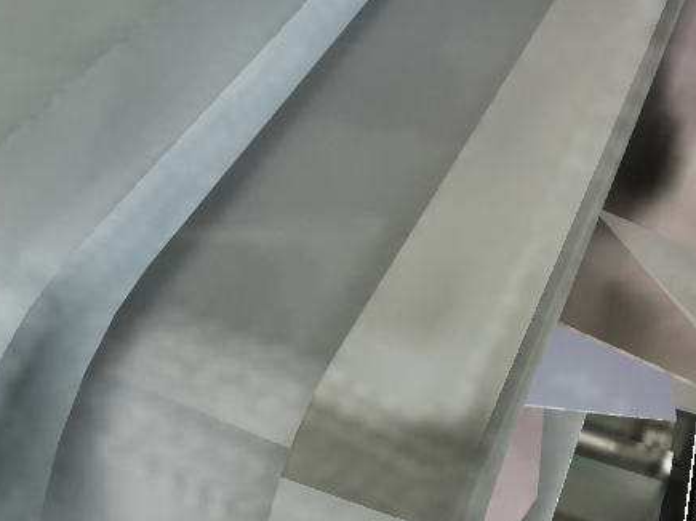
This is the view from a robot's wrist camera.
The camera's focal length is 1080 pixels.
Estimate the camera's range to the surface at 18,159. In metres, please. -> About 0.156 metres.
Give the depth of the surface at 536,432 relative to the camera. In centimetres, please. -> About 47.5 centimetres.
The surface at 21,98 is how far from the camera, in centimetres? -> About 20.7 centimetres.
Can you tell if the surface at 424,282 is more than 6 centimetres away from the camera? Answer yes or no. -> Yes.
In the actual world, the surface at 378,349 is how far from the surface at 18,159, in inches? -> About 2.4 inches.
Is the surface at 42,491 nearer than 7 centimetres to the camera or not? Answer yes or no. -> No.
